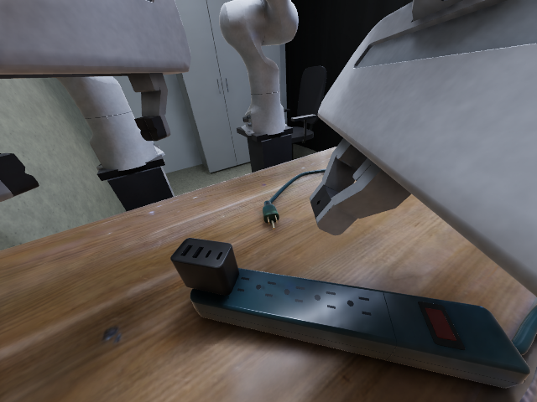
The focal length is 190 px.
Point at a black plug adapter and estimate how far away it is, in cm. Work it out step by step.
Pixel: (214, 259)
Endpoints: (170, 257), (238, 271)
Apparent size = √((238 − 170)² + (271 − 257)²) = 69 px
True size ≈ 6.6 cm
Distance from the camera = focal length × true size / apparent size = 190 × 6.6 / 69 = 18.2 cm
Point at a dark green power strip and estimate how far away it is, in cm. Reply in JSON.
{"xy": [478, 333], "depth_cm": 14.2}
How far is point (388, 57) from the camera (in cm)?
10.3
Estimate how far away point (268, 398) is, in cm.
14.6
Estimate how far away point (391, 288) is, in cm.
21.0
